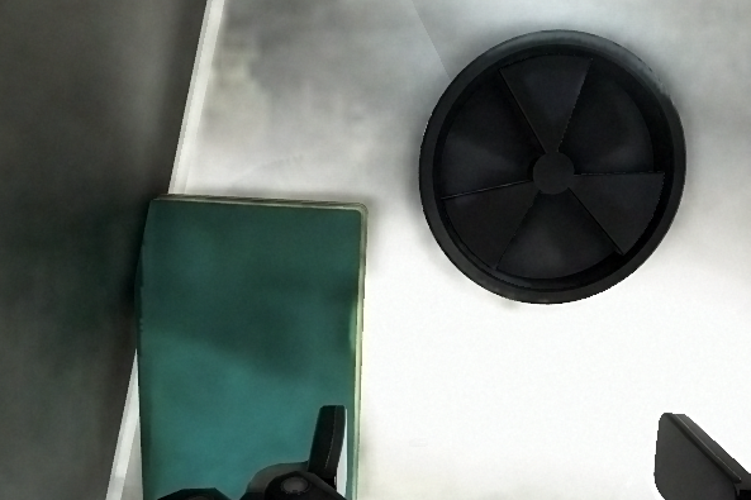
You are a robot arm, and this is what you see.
What vertical jog, in the gripper frame, puts the fingertips in line with the black sink strainer at pixel <546, 187>? Reply in plain English.
Shift 2.7 inches up to line up.
What vertical jog, in the gripper frame, puts the fingertips in line with pixel <556, 431>? Reply in plain English.
Shift 1.0 inches down to line up.
What vertical jog, in the gripper frame, puts the fingertips in line with pixel <110, 266>? Reply in plain English.
Shift 1.8 inches up to line up.
What depth does the camera see the black sink strainer at pixel <546, 187> at? Reply in plain English.
Looks like 7.4 inches.
